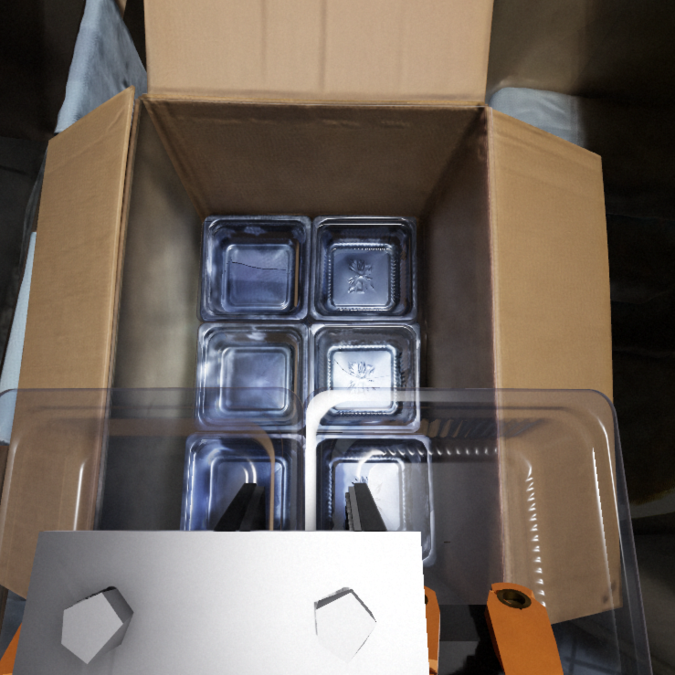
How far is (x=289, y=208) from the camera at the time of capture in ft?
1.47

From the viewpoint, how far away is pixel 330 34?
314mm

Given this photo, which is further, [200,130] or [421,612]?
[200,130]

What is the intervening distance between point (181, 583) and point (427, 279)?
1.441 ft

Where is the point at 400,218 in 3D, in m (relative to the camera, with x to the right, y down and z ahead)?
(0.061, -0.115, 0.458)

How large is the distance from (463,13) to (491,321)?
0.658ft

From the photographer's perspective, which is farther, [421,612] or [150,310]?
[150,310]

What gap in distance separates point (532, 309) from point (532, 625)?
25.5cm

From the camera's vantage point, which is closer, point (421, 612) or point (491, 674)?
point (421, 612)

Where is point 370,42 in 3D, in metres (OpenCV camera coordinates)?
(0.021, -0.195, 0.315)

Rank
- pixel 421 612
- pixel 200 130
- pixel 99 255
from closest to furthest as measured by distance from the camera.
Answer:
pixel 421 612 → pixel 99 255 → pixel 200 130

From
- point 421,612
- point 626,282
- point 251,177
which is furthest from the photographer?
point 626,282

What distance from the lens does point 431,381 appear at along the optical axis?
0.42 meters

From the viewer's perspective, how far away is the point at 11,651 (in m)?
0.07

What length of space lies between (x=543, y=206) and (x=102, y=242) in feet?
0.97

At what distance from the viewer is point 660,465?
1.07 m

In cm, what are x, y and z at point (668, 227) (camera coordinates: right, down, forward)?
(76.5, -25.2, 111.0)

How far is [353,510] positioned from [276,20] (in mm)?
316

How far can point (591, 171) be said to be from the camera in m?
0.36

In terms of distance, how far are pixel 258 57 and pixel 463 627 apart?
342 millimetres

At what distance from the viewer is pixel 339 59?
0.32 m

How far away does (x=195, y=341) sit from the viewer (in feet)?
1.51

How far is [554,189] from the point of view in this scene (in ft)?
1.10
